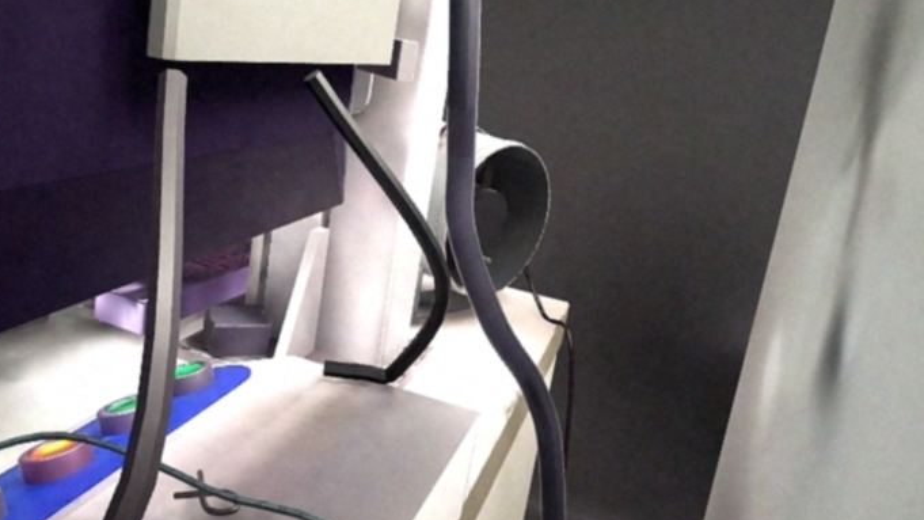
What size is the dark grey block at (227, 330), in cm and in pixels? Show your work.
Physical size ≈ 5.4 cm
Edges: (203, 330), (271, 330)
Apparent size = 271 - 203 = 68 px
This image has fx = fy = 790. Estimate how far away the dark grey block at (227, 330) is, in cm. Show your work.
Distance from the camera = focal length * physical size / apparent size = 790 * 5.4 / 68 = 62.7 cm
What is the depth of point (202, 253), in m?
0.389
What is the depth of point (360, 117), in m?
0.580
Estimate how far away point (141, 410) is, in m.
0.199
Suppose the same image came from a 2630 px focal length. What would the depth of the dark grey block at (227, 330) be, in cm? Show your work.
Distance from the camera = focal length * physical size / apparent size = 2630 * 5.4 / 68 = 208.9 cm
